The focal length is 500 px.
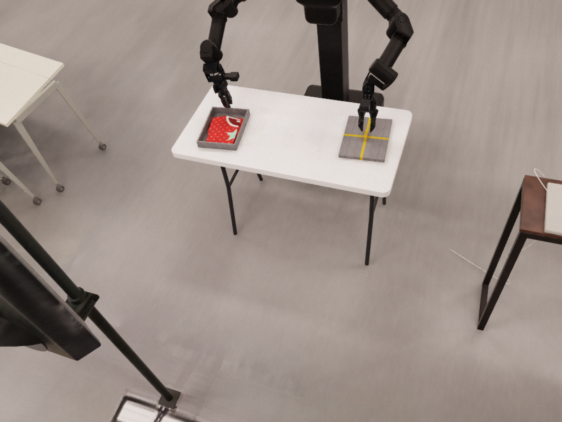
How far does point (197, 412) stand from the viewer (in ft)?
8.591

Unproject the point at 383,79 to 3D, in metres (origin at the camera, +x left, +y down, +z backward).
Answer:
(-0.483, -0.617, -2.371)

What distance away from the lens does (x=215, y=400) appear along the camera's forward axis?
2.645 m

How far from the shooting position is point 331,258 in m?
3.090

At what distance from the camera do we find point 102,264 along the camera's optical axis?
10.736 feet

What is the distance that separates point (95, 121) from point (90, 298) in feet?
9.012

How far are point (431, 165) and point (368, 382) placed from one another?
157.5 centimetres

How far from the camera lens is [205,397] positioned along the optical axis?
2.662m

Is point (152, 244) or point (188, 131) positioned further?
point (152, 244)

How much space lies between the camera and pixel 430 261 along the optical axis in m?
2.997

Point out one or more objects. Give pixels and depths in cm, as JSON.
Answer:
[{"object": "box", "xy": [200, 141], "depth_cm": 271.0}]

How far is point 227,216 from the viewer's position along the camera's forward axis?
338.7 cm

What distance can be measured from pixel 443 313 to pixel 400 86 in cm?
195.5

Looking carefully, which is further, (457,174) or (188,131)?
(457,174)

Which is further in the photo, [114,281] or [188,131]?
[114,281]

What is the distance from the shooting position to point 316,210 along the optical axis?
3.328 metres

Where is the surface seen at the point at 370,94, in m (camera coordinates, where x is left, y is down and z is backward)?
(-0.431, -0.557, -2.414)

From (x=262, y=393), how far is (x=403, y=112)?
1677mm
